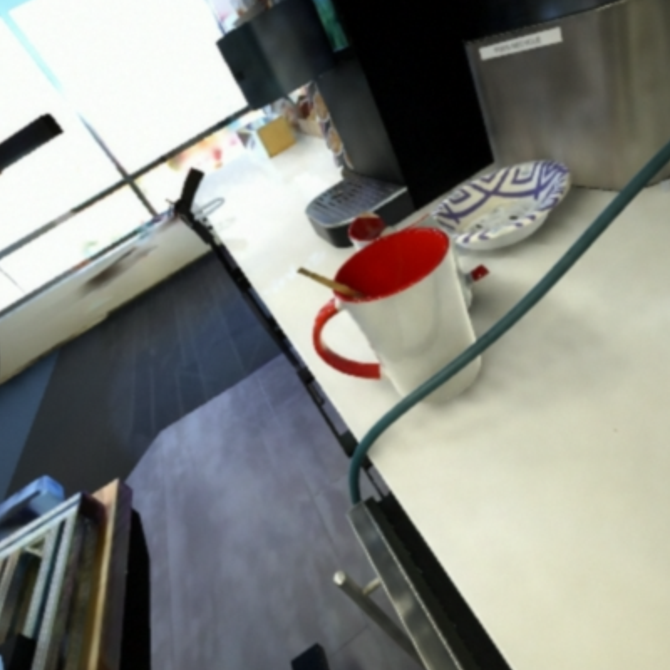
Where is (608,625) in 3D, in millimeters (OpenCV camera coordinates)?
(126, 134, 195)

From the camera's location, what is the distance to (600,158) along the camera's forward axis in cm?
45.2

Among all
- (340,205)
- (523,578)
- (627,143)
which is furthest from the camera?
(340,205)

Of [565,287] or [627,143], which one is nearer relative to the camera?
[565,287]

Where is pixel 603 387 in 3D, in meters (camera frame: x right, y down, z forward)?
(0.181, 0.036, 0.290)

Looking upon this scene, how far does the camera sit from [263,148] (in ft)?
4.968

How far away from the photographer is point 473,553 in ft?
0.814

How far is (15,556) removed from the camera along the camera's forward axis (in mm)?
548

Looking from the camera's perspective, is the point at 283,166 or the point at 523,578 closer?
the point at 523,578

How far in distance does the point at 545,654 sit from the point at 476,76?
0.580 metres

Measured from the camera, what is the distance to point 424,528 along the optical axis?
10.78 inches

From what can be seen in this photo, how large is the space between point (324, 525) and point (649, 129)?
1.280 metres

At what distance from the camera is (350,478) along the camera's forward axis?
0.358 metres

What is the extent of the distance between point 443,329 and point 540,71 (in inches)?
13.07

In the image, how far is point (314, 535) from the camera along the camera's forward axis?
1.360 m

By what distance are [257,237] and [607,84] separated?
0.653 m

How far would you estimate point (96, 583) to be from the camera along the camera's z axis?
0.506m
